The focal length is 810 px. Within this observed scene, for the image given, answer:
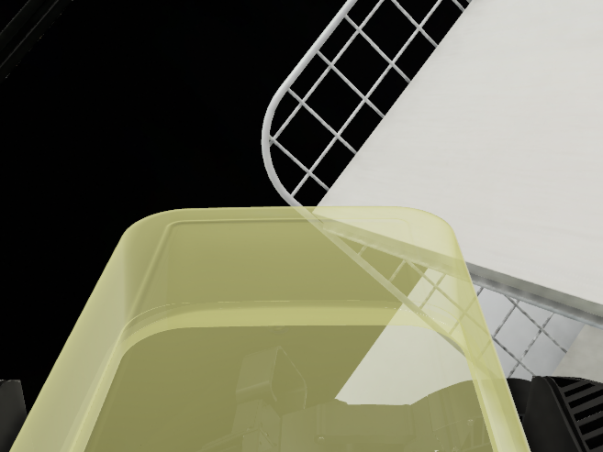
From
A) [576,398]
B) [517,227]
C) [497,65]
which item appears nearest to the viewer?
[576,398]

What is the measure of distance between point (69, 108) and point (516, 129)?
100.9cm

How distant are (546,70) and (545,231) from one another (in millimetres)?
92

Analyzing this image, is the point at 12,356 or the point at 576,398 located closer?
the point at 576,398

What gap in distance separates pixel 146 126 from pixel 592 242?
1088 mm

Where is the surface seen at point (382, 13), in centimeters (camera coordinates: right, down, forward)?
(13.6, -35.9, 135.5)

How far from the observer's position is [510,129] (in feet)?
1.02

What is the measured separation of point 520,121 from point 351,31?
1.09m

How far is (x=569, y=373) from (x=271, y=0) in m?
0.93

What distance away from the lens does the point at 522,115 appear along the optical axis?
0.31 metres

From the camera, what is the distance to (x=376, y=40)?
4.532 feet

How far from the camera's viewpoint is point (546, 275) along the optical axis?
0.24 meters

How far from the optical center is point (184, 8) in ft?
4.12

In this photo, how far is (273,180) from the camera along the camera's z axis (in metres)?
0.40

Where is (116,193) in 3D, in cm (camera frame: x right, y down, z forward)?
(-28.2, -4.9, 123.6)

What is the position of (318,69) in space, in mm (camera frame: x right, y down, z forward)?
(27, -258, 1324)

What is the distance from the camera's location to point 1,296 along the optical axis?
3.984ft

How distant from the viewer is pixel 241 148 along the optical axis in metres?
1.30

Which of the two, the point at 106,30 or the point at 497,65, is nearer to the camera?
the point at 497,65

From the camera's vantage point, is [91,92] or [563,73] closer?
[563,73]

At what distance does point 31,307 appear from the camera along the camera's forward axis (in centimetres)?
122.9

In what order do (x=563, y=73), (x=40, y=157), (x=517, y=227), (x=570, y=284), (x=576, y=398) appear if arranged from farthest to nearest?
(x=40, y=157), (x=563, y=73), (x=517, y=227), (x=570, y=284), (x=576, y=398)

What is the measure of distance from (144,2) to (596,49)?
101.0 centimetres
